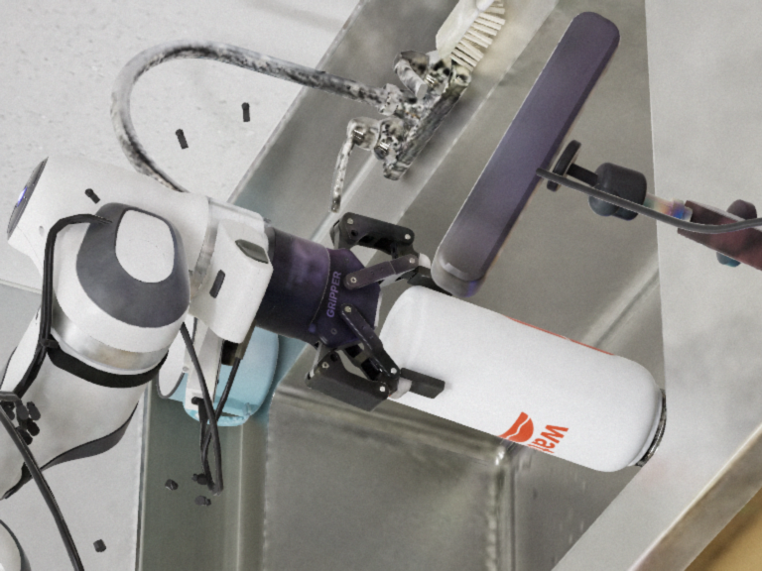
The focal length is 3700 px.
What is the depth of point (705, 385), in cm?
265.8
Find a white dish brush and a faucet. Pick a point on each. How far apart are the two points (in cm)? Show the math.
White dish brush: at (461, 21), depth ≈ 324.7 cm
Faucet: at (400, 152), depth ≈ 335.8 cm
Difference across the image ≈ 12.5 cm
Depth difference = 335.8 - 324.7 = 11.1 cm
Straight-line distance = √(difference across the image² + depth difference²) = √(12.5² + 11.1²) = 16.7 cm
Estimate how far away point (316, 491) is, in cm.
354.5
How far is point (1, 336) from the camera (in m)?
3.589
